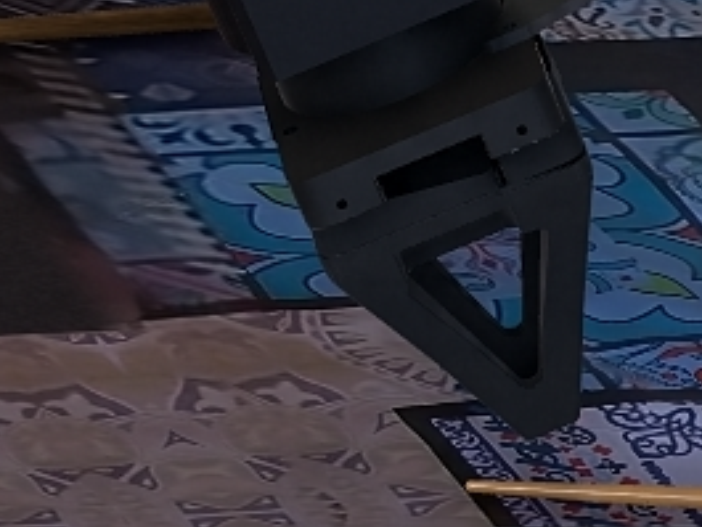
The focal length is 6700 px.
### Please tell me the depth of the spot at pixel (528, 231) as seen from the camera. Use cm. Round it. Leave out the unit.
158

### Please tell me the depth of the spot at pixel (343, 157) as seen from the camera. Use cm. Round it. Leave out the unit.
155

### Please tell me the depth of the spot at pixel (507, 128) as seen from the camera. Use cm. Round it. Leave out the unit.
155

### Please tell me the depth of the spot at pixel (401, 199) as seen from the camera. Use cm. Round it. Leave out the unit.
157

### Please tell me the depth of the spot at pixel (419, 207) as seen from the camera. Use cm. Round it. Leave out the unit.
157

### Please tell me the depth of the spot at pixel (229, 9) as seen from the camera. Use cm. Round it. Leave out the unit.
156

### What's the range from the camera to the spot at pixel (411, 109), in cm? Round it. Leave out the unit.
156

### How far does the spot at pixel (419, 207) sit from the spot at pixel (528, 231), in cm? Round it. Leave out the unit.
3

